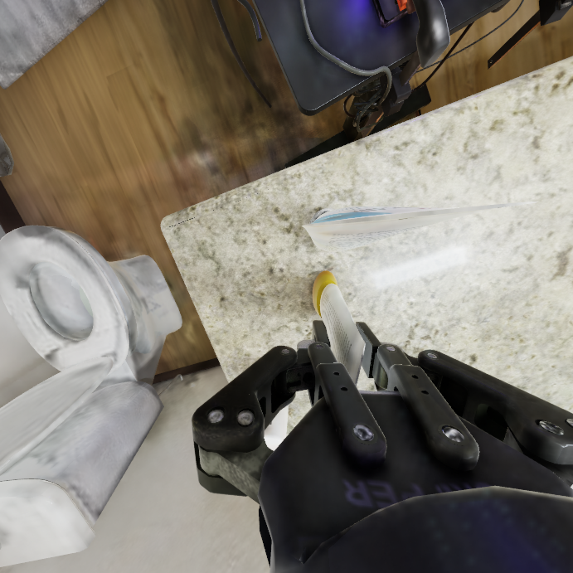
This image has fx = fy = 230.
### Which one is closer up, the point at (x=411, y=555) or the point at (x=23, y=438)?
the point at (x=411, y=555)

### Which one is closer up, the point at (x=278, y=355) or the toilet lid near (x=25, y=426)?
the point at (x=278, y=355)

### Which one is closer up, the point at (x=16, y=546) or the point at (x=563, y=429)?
the point at (x=563, y=429)

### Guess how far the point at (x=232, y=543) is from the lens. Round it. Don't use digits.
forty-two centimetres

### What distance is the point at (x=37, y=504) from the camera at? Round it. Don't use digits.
forty-five centimetres

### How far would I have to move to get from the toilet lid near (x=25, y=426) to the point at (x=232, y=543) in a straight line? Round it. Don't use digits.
fifty-five centimetres

